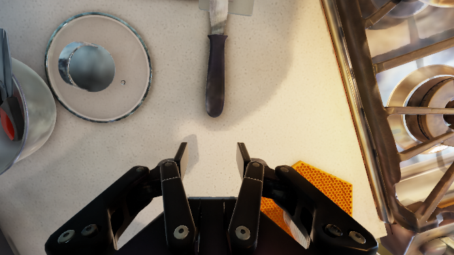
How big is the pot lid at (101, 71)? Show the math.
True span: about 17.4 cm
Edges: (57, 27), (138, 108)
Span in pixels = sqrt((138 - 57)^2 + (108 - 27)^2) = 115 px
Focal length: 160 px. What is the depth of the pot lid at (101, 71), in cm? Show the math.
Depth = focal length * true span / span in pixels = 160 * 17.4 / 115 = 24.2 cm
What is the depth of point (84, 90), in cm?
23.7
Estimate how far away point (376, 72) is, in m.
0.218
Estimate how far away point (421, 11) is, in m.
0.270
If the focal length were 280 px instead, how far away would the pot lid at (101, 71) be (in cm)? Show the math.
Depth = focal length * true span / span in pixels = 280 * 17.4 / 115 = 42.4 cm
